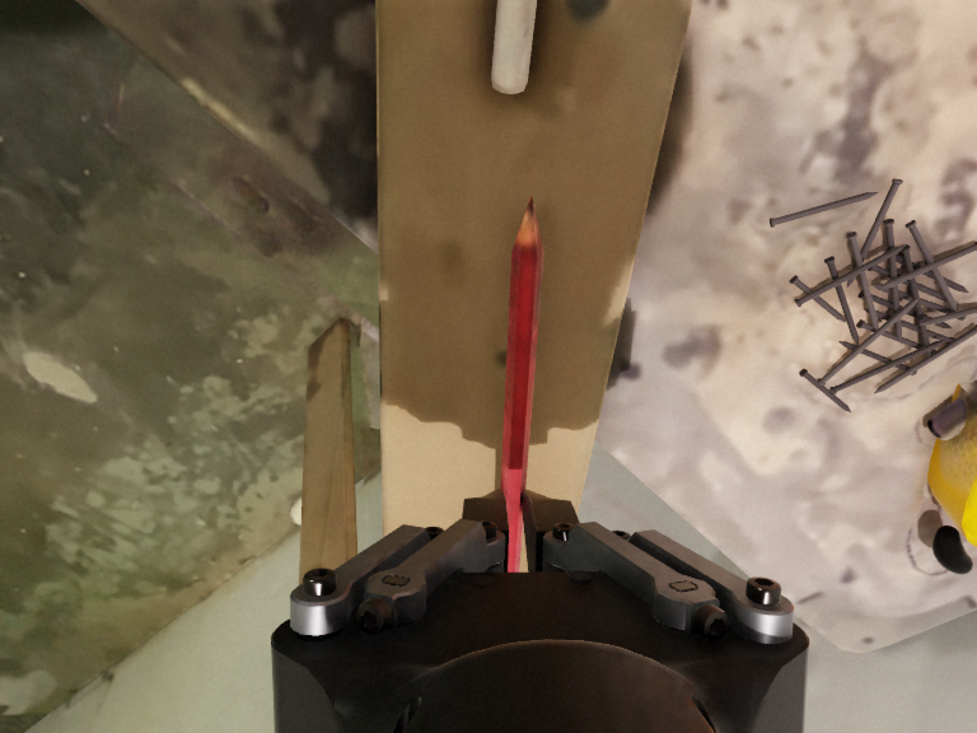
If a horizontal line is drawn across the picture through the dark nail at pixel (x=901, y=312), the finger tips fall below it.
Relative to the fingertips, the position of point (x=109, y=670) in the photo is lower.
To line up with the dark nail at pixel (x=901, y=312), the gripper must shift right.
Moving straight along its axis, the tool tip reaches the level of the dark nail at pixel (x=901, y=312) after 11 millimetres.
